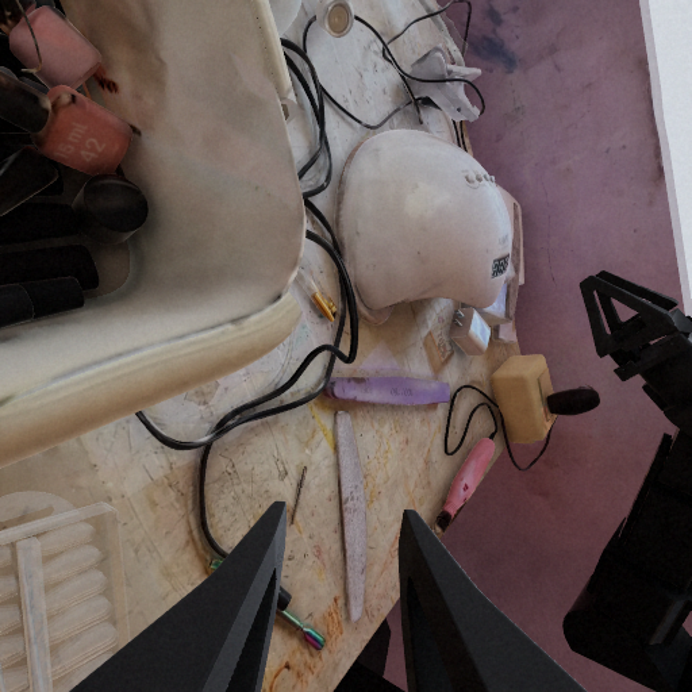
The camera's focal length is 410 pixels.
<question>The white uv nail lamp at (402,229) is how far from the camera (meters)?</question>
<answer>0.328 meters or so.</answer>
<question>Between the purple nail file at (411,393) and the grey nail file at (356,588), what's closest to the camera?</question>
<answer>Closer: the grey nail file</answer>
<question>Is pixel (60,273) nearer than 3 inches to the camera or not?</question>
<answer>No</answer>
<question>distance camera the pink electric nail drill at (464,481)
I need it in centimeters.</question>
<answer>The camera is 43.5 centimeters from the pink electric nail drill at (464,481).</answer>
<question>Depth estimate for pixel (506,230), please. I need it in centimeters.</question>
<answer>About 35.9 centimeters.</answer>
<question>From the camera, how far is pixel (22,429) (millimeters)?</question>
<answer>Roughly 89 millimeters.</answer>
